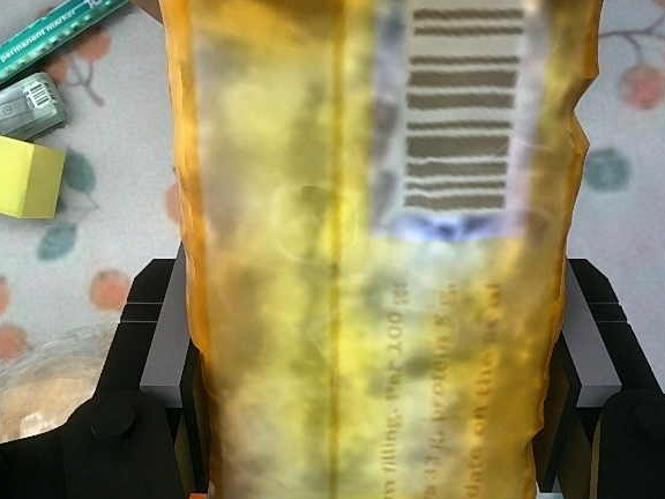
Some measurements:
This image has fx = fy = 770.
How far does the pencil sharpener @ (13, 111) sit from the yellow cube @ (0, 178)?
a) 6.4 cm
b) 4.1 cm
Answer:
b)
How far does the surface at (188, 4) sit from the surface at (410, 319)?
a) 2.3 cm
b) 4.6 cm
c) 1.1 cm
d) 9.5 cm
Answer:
b)
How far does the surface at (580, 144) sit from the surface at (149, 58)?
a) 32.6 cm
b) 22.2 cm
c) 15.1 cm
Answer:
a)
